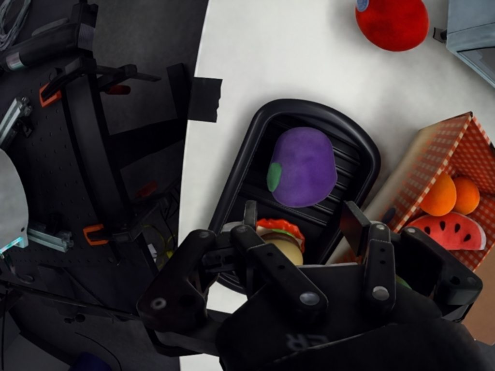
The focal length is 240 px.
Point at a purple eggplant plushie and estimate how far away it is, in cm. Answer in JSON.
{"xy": [311, 171], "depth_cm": 20.9}
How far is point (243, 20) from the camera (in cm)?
22.5
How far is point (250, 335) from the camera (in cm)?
6.3
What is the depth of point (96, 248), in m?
0.308
